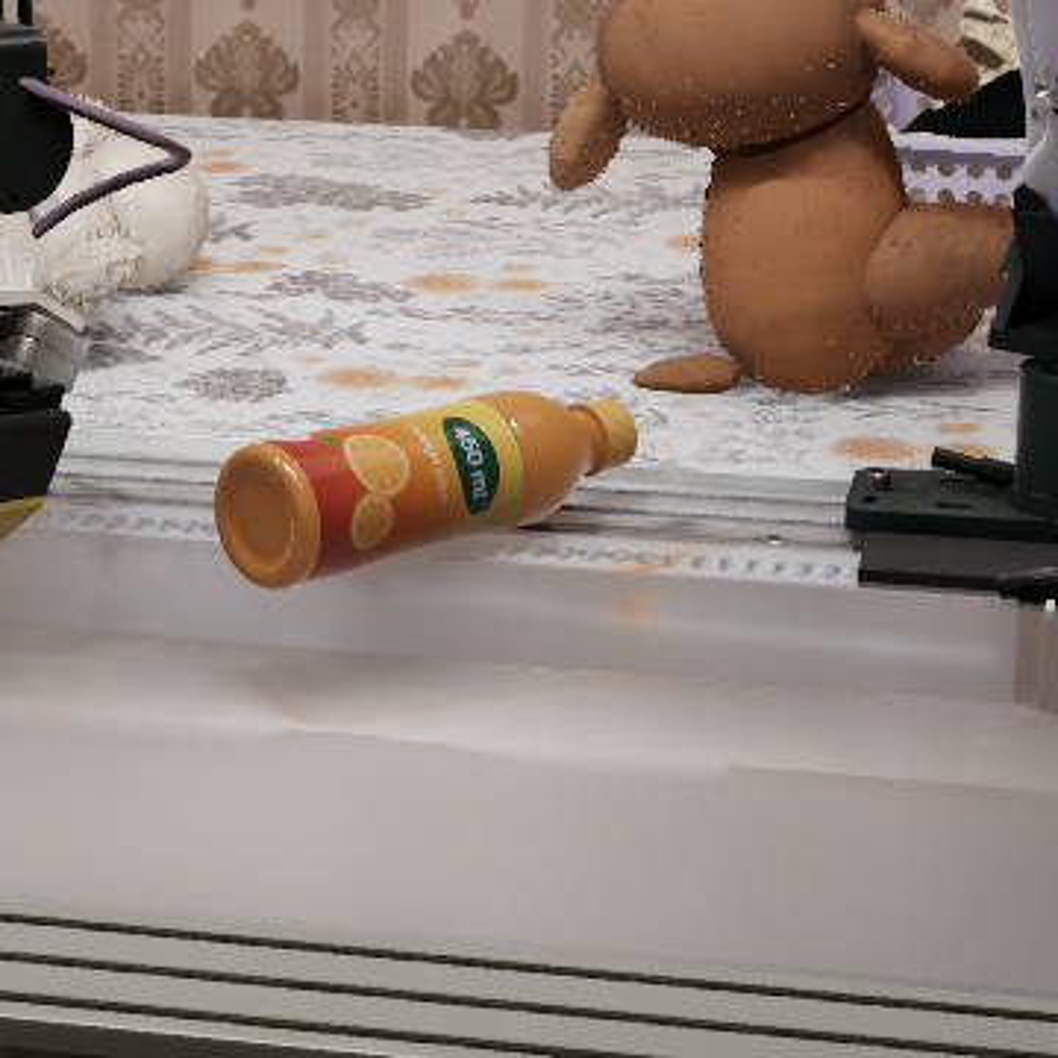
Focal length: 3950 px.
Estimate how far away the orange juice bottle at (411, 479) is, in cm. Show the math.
True size: about 5.5 cm
Edge pixels: (396, 418), (428, 546)
Apparent size = sqrt((428 - 396)^2 + (546 - 418)^2) = 132 px
Distance = focal length * true size / apparent size = 3950 * 5.5 / 132 = 164.6 cm
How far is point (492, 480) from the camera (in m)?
1.66
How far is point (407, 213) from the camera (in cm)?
227.5
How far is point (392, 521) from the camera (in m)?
1.62
